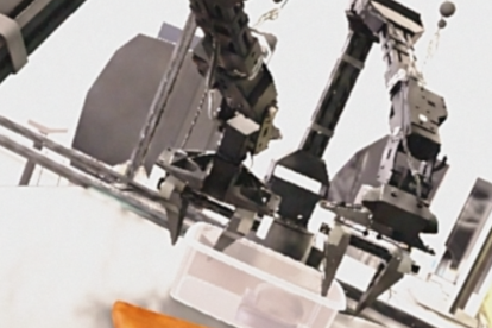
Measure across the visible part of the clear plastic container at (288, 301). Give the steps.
Real size ≈ 18.8 cm
Edge pixels: (183, 257), (331, 322)
Size in pixels = √((331 − 183)² + (322 − 257)²) = 162 px
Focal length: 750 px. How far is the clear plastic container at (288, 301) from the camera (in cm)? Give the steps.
Depth = focal length × real size ÷ size in pixels = 750 × 18.8 ÷ 162 = 87.0 cm
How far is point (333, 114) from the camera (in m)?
1.178
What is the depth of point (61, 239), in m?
0.919
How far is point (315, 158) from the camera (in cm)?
118.3
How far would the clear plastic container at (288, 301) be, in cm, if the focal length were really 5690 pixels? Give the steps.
Depth = focal length × real size ÷ size in pixels = 5690 × 18.8 ÷ 162 = 660.3 cm
